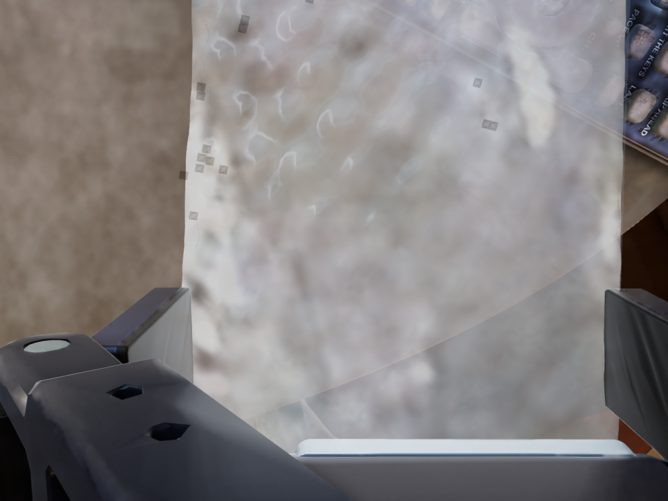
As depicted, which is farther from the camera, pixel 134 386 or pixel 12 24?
pixel 12 24

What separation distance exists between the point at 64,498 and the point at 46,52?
19.7 centimetres

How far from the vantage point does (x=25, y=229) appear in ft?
0.744

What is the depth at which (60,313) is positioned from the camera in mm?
231

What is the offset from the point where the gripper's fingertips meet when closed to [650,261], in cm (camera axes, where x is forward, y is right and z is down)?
(28.8, 19.6, -0.8)

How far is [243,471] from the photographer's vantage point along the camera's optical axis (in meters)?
0.039

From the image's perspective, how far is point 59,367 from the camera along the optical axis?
69 millimetres

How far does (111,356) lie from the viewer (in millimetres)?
72

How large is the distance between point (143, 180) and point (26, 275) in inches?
2.24

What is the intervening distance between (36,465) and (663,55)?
177 millimetres

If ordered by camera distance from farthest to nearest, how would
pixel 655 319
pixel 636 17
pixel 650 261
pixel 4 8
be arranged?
pixel 650 261
pixel 4 8
pixel 636 17
pixel 655 319

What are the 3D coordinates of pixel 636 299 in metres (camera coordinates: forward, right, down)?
(0.111, 0.052, 0.009)

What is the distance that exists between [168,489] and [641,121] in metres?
0.178

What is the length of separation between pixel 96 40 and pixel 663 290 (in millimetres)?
376

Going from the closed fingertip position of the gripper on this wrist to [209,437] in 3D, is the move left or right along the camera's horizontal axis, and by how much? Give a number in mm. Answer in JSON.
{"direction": "left", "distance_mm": 20}

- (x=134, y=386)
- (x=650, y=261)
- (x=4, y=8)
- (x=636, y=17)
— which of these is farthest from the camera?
(x=650, y=261)

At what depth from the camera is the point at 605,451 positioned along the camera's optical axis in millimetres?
56

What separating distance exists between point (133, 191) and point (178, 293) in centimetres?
11.7

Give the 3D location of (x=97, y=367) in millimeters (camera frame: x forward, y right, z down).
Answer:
(69, -25, 13)

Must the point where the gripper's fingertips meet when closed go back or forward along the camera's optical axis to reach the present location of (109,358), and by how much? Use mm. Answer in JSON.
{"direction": "back", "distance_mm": 61}

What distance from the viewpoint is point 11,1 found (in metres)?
0.213

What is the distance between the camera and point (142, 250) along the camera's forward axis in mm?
223

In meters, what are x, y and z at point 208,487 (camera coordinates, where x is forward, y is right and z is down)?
(0.037, -0.007, 0.014)

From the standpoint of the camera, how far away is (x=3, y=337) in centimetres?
23.5

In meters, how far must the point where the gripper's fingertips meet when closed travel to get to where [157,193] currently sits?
0.118

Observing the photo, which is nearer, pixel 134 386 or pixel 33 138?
pixel 134 386

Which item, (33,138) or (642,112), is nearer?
(642,112)
